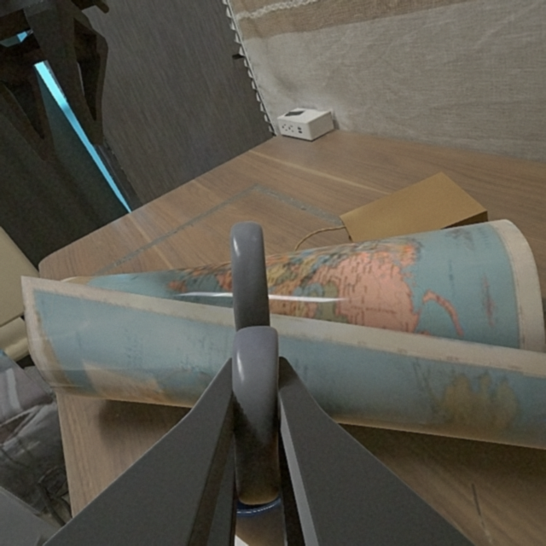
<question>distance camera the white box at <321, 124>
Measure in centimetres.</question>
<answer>approx. 93.5 centimetres</answer>
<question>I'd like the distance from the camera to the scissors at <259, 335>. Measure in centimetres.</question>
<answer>approx. 9.6 centimetres</answer>
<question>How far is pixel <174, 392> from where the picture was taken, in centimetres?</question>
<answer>approx. 33.8 centimetres</answer>
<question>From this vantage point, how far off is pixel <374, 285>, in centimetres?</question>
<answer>approx. 30.0 centimetres</answer>
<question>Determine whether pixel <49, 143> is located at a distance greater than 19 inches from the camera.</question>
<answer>no</answer>
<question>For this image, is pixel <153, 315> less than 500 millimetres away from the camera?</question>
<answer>yes</answer>
